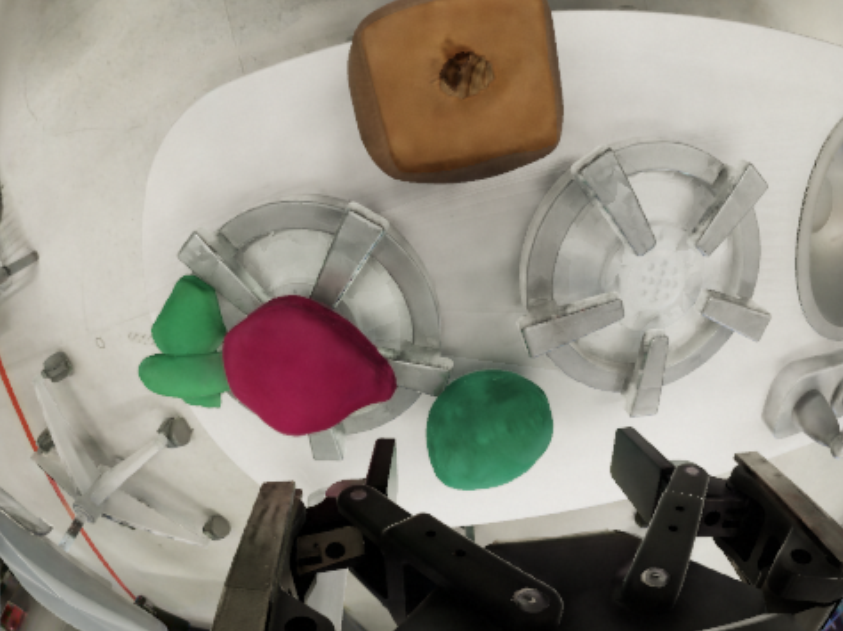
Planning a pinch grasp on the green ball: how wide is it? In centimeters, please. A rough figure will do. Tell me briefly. The true width of the green ball is 6 centimetres.
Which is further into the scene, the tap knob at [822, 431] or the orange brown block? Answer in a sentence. Checking the tap knob at [822, 431] against the orange brown block, the farther from the camera turns out to be the tap knob.
